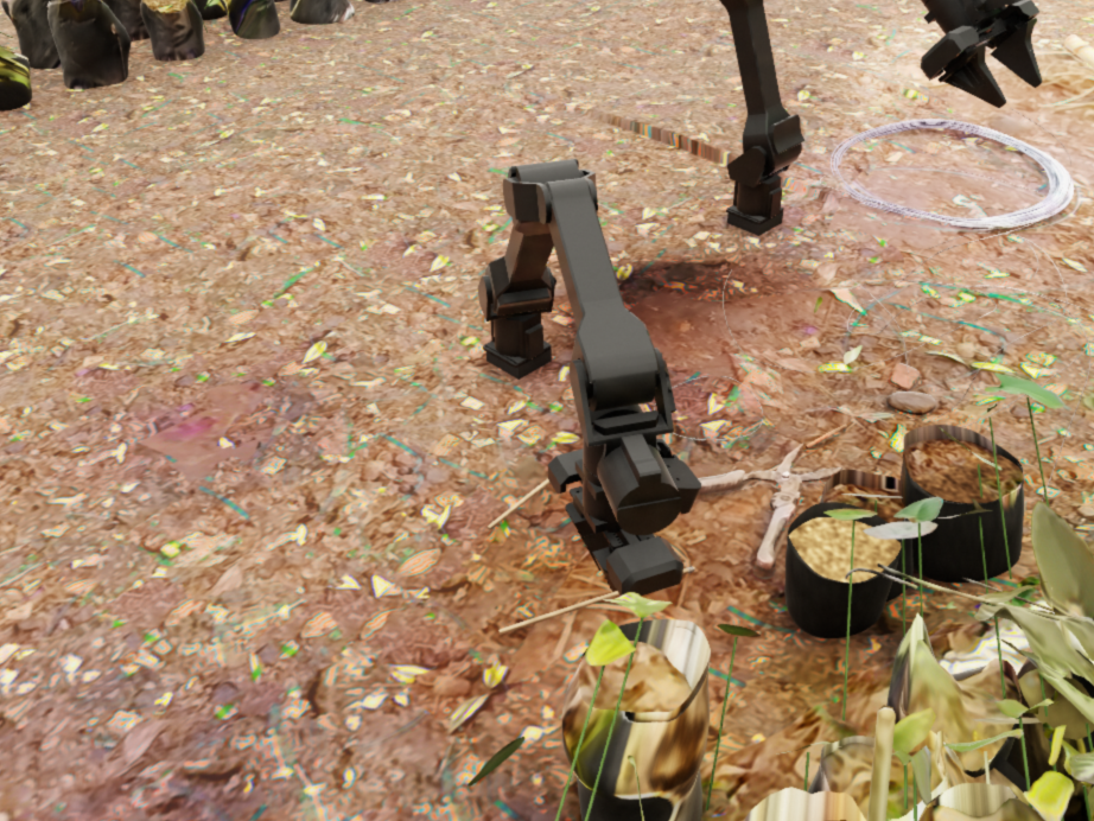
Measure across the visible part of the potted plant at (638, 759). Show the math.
Physical size ≈ 10.6 cm
Endpoints: (563, 747), (699, 770)
Size in pixels = √((699 − 563)² + (770 − 747)²) = 138 px
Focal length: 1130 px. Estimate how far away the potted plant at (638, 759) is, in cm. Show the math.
Depth = focal length × physical size ÷ size in pixels = 1130 × 10.6 ÷ 138 = 86.8 cm
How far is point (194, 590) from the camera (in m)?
1.18
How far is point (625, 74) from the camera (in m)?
2.23
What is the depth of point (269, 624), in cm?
114.0
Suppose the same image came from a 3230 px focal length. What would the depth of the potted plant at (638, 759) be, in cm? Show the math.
Depth = focal length × physical size ÷ size in pixels = 3230 × 10.6 ÷ 138 = 248.1 cm
